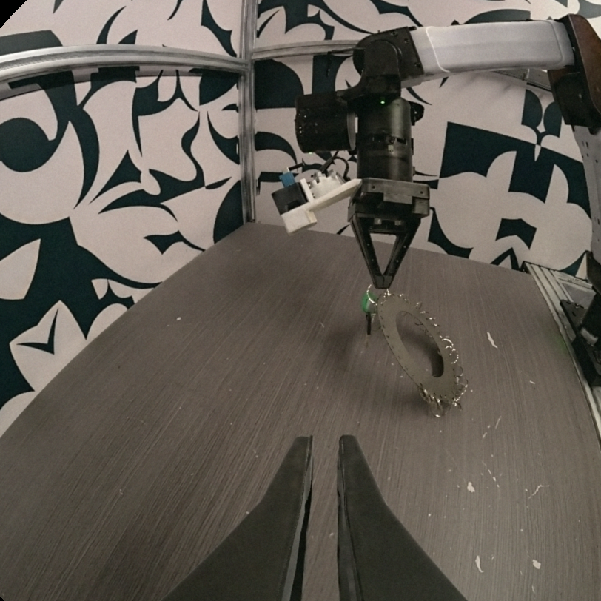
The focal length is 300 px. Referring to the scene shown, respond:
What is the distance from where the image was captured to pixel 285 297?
18.25 inches

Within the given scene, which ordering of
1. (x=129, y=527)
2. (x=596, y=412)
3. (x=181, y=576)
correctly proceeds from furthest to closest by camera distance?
(x=596, y=412), (x=129, y=527), (x=181, y=576)

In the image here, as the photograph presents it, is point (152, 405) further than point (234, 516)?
Yes

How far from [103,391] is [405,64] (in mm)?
487

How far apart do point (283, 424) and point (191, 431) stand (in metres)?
0.095

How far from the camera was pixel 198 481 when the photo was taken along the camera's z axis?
0.735ft

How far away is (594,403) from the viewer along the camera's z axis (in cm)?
24.5

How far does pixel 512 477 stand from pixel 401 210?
0.288m

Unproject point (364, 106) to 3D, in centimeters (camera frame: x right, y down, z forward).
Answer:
(6.3, -20.6, 26.7)

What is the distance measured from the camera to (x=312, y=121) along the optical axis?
0.915 ft

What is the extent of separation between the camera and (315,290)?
0.481 m

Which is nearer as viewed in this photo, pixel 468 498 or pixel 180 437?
pixel 468 498

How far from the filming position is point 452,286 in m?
0.489

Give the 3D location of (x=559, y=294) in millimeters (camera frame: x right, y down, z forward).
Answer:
(554, -20, 472)

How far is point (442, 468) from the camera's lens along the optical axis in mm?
224

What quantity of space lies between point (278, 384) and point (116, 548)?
0.795 feet

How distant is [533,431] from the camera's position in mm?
238
